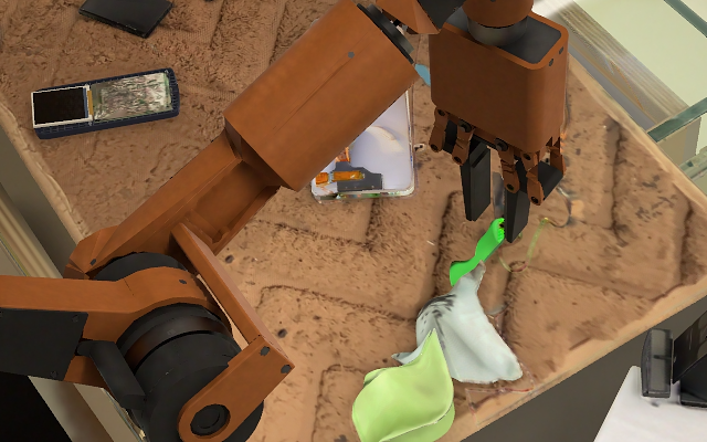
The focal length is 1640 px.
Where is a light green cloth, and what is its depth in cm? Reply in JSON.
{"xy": [412, 395], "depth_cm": 109.0}
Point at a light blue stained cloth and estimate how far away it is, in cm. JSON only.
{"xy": [487, 356], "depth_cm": 111.0}
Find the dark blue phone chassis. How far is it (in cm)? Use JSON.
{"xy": [49, 135], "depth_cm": 125.5}
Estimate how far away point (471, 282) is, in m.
1.134
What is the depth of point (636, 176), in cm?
120.4
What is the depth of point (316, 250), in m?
1.183
